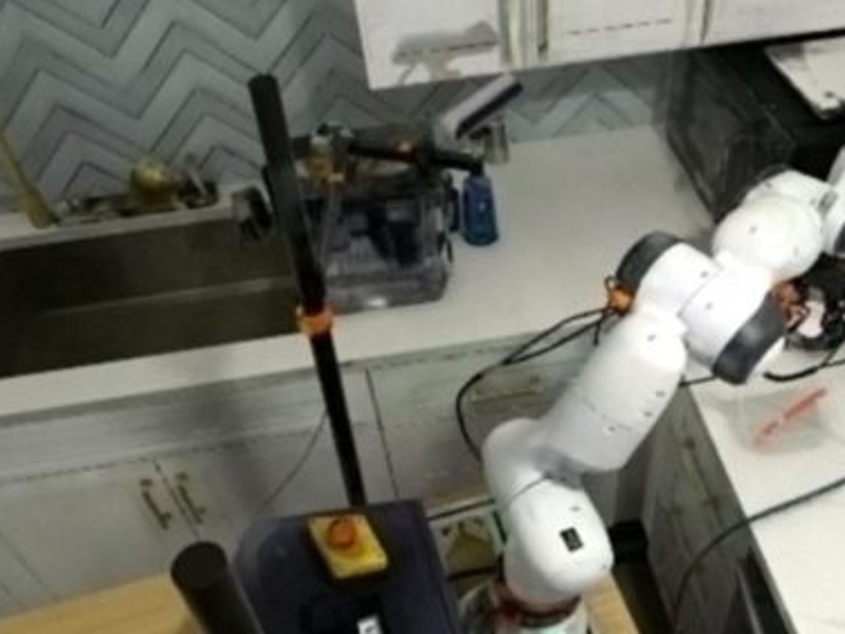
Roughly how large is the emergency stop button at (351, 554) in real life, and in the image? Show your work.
Real size ≈ 11.1 cm
Edges: (333, 517), (367, 584)
Size in pixels = sqrt((367 - 333)^2 + (584 - 517)^2) = 75 px
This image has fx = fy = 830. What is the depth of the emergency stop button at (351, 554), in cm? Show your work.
Depth = focal length * real size / size in pixels = 830 * 11.1 / 75 = 122.8 cm
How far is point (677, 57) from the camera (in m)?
1.778
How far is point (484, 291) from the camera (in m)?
1.681
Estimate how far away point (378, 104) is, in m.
1.918
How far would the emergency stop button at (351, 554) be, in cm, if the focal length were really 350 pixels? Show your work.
Depth = focal length * real size / size in pixels = 350 * 11.1 / 75 = 51.8 cm
